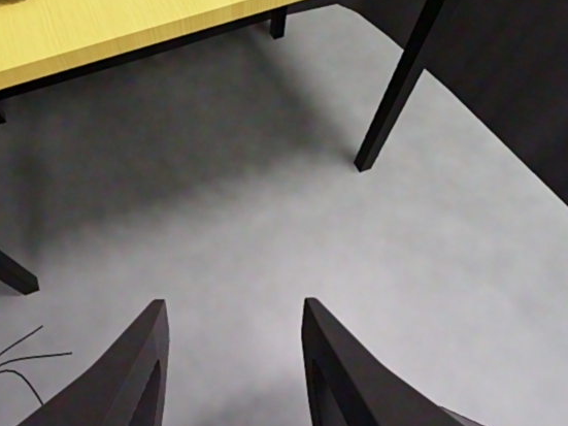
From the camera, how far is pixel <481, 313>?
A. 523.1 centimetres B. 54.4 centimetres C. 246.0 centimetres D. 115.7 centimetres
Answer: D. 115.7 centimetres
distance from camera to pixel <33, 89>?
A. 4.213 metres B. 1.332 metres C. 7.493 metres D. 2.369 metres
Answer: B. 1.332 metres
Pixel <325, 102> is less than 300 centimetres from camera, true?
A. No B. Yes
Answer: B. Yes
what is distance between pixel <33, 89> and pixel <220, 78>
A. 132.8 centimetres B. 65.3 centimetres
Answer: B. 65.3 centimetres
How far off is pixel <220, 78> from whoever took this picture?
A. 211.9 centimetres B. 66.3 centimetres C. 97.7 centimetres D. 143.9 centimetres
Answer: D. 143.9 centimetres
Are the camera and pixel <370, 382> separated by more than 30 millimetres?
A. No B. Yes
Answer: B. Yes
